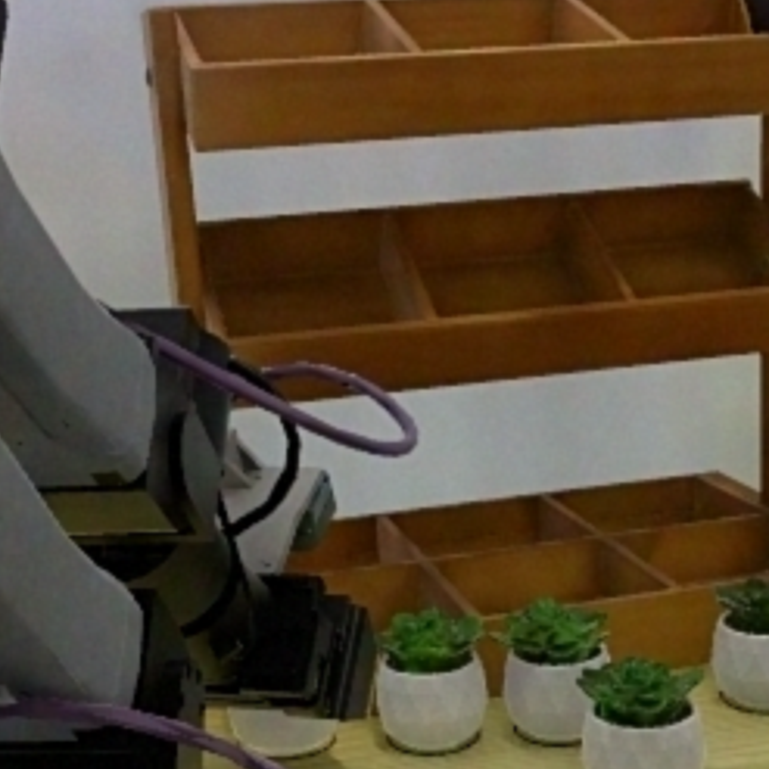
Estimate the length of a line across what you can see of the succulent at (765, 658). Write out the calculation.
Physical span ~ 7.2 cm
Opposite edges: (765, 582), (765, 709)
Apparent span = 709 - 582 = 127 px
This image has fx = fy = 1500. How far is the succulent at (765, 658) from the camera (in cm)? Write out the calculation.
Depth = focal length * physical span / apparent span = 1500 * 7.2 / 127 = 85.0 cm
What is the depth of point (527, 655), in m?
0.808
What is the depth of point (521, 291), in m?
0.979
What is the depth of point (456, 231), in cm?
98.2
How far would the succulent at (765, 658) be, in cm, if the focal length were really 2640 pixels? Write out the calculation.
Depth = focal length * physical span / apparent span = 2640 * 7.2 / 127 = 149.7 cm
